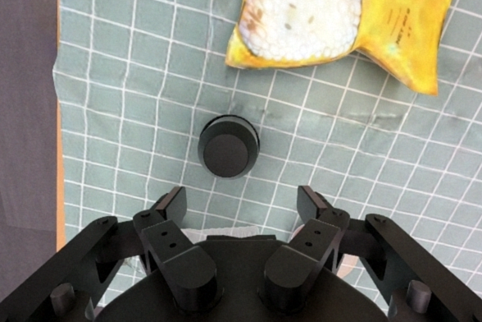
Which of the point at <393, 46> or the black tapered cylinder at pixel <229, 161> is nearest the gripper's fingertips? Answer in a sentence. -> The answer is the black tapered cylinder at pixel <229, 161>.
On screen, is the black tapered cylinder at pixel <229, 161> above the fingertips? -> Yes.
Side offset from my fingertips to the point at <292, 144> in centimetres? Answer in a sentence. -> It's 7.2 centimeters to the right.
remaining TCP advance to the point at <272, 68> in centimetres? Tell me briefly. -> Looks like 8.9 centimeters.
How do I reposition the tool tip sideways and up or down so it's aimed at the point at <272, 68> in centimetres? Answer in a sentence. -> Shift it 3.4 centimeters to the right and 11.0 centimeters up.
